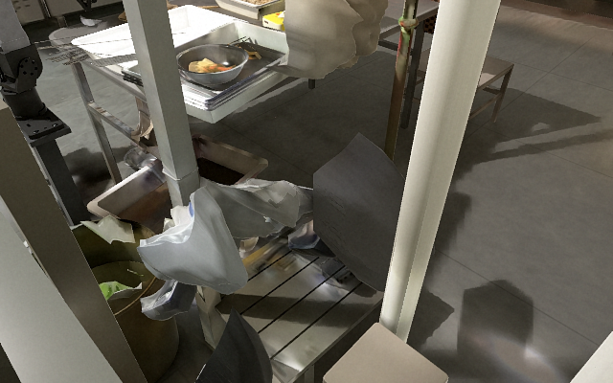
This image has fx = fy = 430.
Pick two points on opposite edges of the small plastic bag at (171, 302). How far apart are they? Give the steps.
Physical size ≈ 6.6 cm
Opposite edges: (163, 284), (176, 314)
Apparent size = √((176 − 163)² + (314 − 284)²) = 33 px
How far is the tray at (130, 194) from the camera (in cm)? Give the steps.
Physical size ≈ 8.0 cm
Opposite edges: (121, 181), (135, 201)
Apparent size = √((135 − 121)² + (201 − 181)²) = 24 px
Distance = focal length × physical size / apparent size = 430 × 8.0 / 24 = 143.3 cm
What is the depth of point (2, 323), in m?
0.204
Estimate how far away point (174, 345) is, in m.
1.083
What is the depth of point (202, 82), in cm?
98.7
